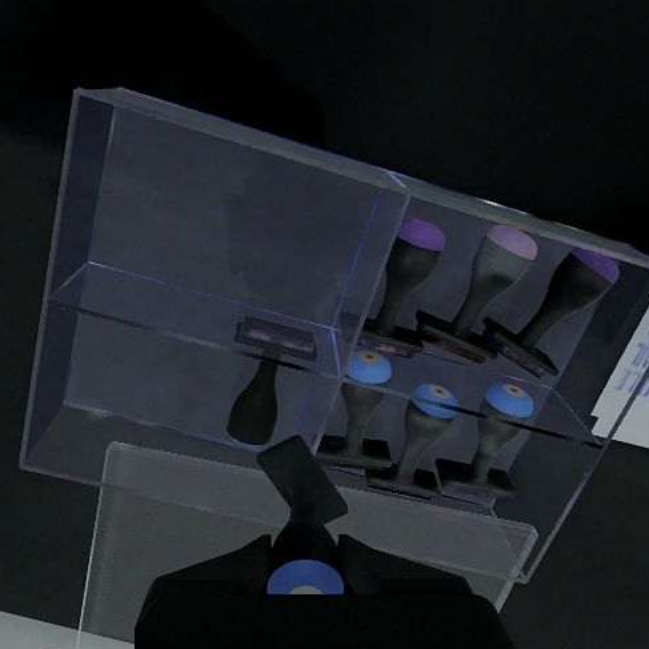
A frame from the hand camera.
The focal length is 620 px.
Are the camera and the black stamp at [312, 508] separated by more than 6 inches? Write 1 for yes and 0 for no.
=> 1
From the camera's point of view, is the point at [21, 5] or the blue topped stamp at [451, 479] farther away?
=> blue topped stamp at [451, 479]
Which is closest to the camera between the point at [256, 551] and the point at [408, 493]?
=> point at [256, 551]
